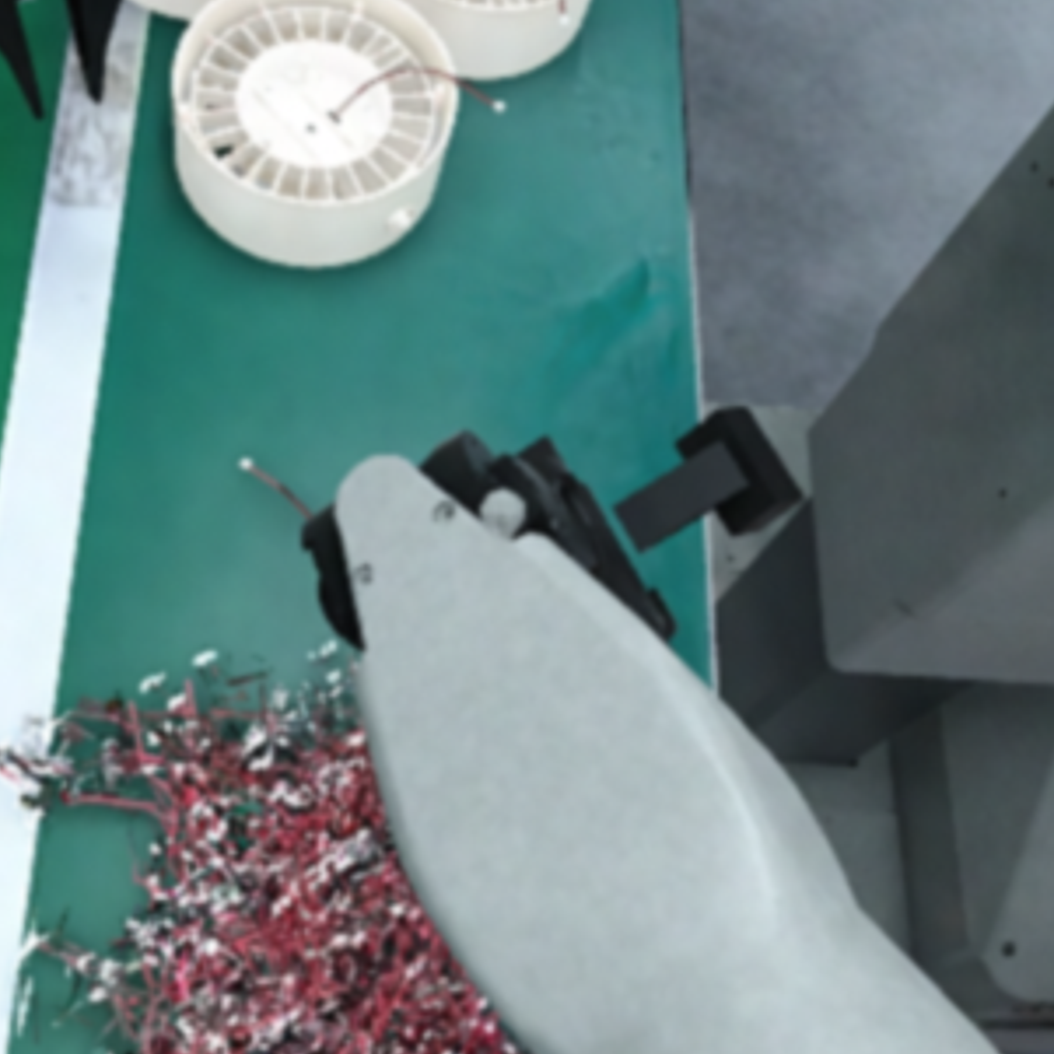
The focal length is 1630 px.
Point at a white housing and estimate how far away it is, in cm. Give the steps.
Location: (306, 148)
Edge pixels: (190, 24), (427, 208)
Apparent size = √((427 - 190)² + (208 - 24)²) = 300 px
Physical size ≈ 15.1 cm
Depth = focal length · physical size / apparent size = 1630 · 15.1 / 300 = 82.0 cm
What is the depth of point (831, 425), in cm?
101.3
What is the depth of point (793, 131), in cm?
187.6
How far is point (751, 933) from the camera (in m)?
0.38
